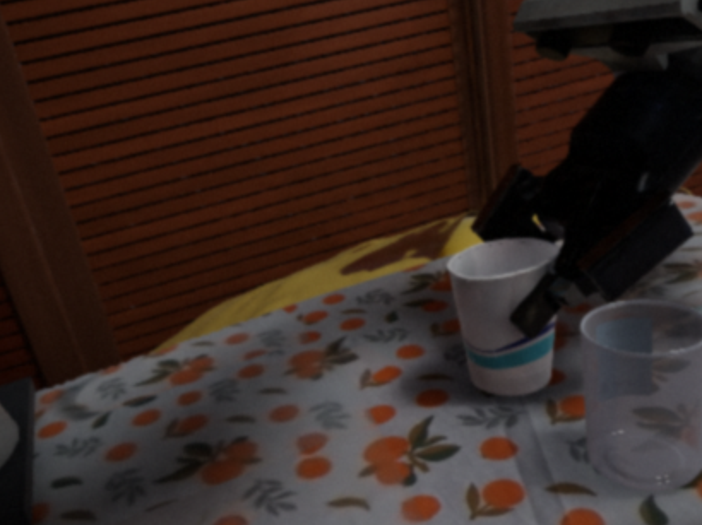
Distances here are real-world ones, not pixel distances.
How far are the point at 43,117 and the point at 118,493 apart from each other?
0.68 meters

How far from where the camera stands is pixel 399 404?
44.2 cm

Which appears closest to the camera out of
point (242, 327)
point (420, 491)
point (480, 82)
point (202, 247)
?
point (420, 491)

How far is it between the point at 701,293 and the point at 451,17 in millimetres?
709

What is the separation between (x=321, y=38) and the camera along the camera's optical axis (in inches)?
40.76

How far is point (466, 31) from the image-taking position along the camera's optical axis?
3.616 feet

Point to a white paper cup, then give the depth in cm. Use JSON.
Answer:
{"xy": [500, 284], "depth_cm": 39.7}

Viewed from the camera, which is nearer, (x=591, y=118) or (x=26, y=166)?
(x=591, y=118)

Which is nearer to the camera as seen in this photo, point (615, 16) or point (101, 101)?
point (615, 16)

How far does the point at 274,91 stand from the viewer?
101.8cm

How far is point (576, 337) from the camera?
1.596ft

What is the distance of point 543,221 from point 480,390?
118mm

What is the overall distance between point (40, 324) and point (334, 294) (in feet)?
1.77

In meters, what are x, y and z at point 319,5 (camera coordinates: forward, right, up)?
(1.010, -0.049, 0.381)

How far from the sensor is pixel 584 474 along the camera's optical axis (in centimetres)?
35.2

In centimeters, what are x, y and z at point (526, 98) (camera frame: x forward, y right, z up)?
(114.5, 29.0, 27.2)

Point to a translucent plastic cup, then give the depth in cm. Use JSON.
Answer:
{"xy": [653, 433], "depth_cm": 31.8}

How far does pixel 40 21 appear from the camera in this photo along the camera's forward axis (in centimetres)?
87.9

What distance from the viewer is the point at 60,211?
94.2cm
